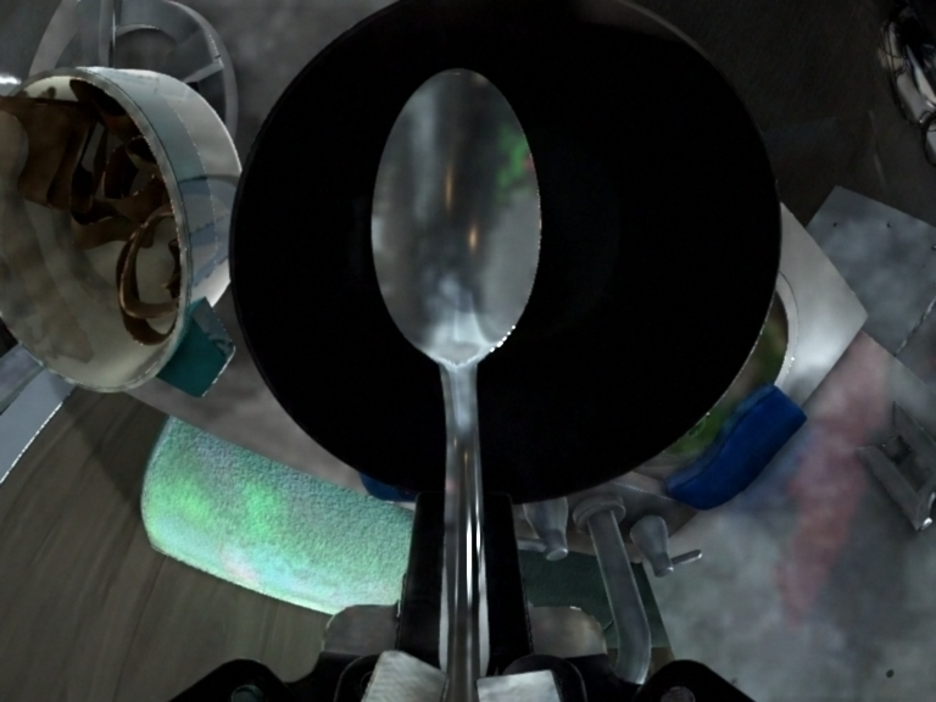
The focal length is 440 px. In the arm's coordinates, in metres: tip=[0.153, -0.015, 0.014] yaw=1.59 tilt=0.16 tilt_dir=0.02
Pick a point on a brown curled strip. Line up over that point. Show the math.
Brown curled strip: at (57, 135)
Going straight down, the gripper lands at: (465, 294)
Error right in the picture ≈ -0.167 m
Error up in the picture ≈ 0.094 m
Picture right, in the arm's axes = (cos(yaw), sin(yaw)) = (cos(1.59), sin(1.59)) = (-0.019, 1.000)
Picture up, in the arm's axes = (-sin(yaw), cos(yaw)) = (-1.000, -0.019)
Move = error right × picture right + error up × picture up = -0.167 × (-0.019, 1.000) + 0.094 × (-1.000, -0.019) = (-0.091, -0.169) m
Goal = tip + move = (0.153, -0.015) + (-0.091, -0.169) = (0.062, -0.184) m
Length of the move = √((-0.091)² + (-0.169)²) = 0.192 m
Lined up before moving (within 0.02 m)? 0.192 ≥ 0.02, so no
